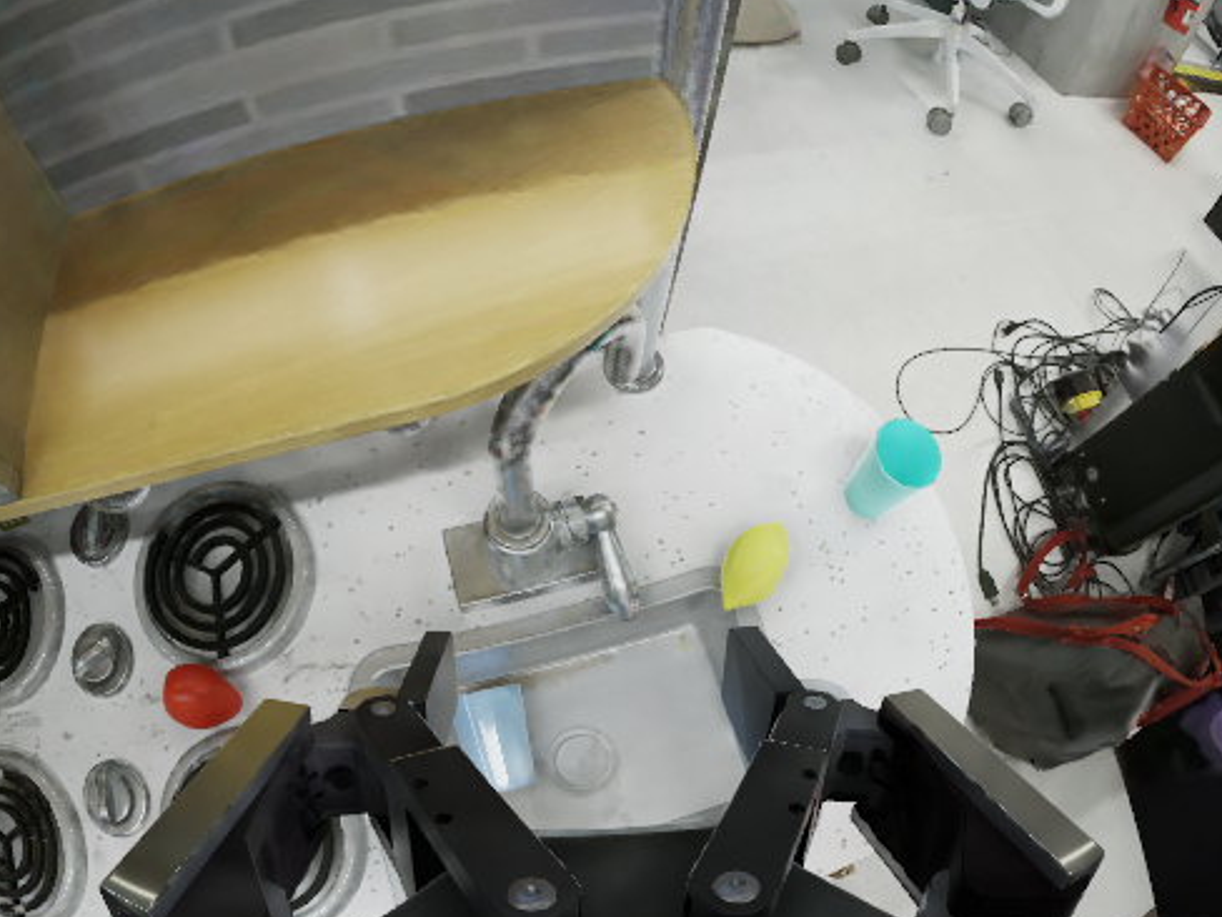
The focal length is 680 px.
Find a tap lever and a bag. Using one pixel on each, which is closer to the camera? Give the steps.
Tap lever: at (597, 512), depth ≈ 37.3 cm
Bag: at (1045, 680), depth ≈ 64.3 cm
Compare the depths: 37.3 < 64.3
Answer: tap lever
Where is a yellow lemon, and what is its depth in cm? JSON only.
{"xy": [754, 557], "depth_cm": 37.5}
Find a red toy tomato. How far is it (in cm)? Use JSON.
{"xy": [196, 692], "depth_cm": 33.1}
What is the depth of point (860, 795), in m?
0.109
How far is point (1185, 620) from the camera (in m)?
0.549
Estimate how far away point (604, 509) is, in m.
0.374
